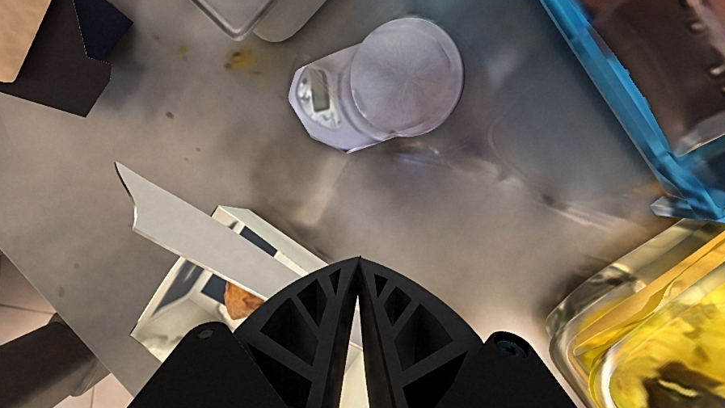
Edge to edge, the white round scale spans 8.6 cm.
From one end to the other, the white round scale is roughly 14.7 cm.
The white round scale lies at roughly 24.4 cm from the camera.
